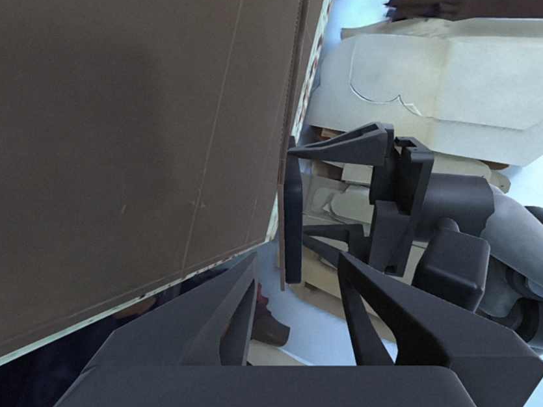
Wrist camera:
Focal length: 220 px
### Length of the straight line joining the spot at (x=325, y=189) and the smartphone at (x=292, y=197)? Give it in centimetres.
136.9

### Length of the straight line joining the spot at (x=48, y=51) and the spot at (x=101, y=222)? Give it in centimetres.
17.5

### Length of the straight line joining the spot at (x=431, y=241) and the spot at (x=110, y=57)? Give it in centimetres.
33.5

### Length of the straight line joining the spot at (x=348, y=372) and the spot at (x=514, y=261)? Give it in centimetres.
17.7

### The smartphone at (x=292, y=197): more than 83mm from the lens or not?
Yes.

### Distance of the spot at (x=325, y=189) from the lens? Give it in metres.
1.445

